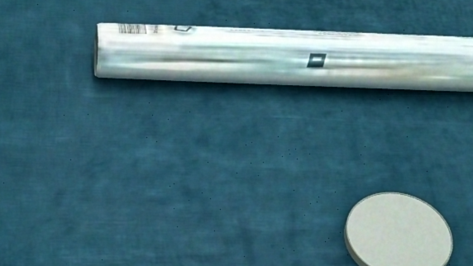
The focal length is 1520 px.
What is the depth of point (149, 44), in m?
1.01
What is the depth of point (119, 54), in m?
1.00
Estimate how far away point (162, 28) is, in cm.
101.7
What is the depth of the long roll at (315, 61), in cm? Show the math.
True span ≈ 3.7 cm
Opposite edges: (315, 85), (317, 31)
Apparent span = sqrt((317 - 315)^2 + (85 - 31)^2) = 54 px
Depth = focal length * true span / apparent span = 1520 * 3.7 / 54 = 104.1 cm
